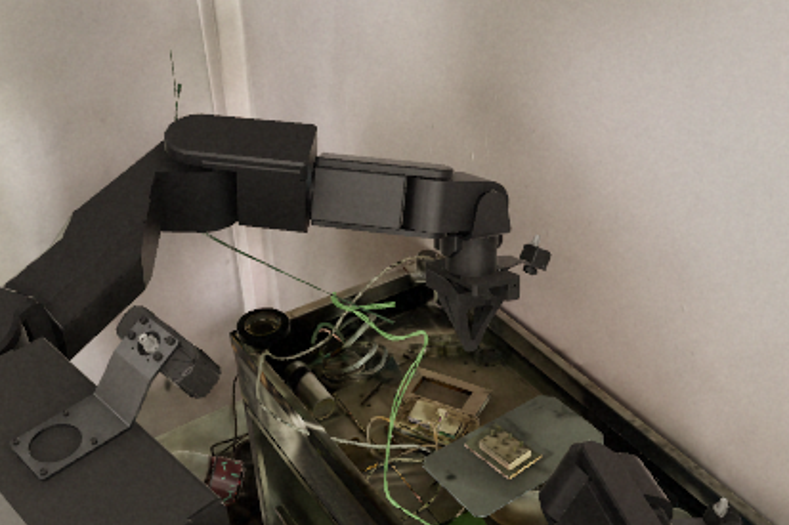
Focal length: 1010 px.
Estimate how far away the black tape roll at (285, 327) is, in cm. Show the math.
Real size ~ 7.4 cm
Edge pixels: (237, 327), (290, 327)
Apparent size = 290 - 237 = 53 px
Depth = focal length * real size / apparent size = 1010 * 7.4 / 53 = 141.0 cm
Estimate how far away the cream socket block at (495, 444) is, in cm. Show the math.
Real size ~ 6.8 cm
Edge pixels: (479, 433), (525, 467)
Apparent size = sqrt((525 - 479)**2 + (467 - 433)**2) = 57 px
Depth = focal length * real size / apparent size = 1010 * 6.8 / 57 = 120.5 cm
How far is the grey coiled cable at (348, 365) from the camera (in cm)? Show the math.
Real size ~ 8.6 cm
Edge pixels: (329, 381), (376, 342)
Apparent size = sqrt((376 - 329)**2 + (381 - 342)**2) = 61 px
Depth = focal length * real size / apparent size = 1010 * 8.6 / 61 = 142.4 cm
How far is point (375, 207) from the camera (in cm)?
110.1
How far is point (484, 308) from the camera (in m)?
1.182
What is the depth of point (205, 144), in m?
1.098
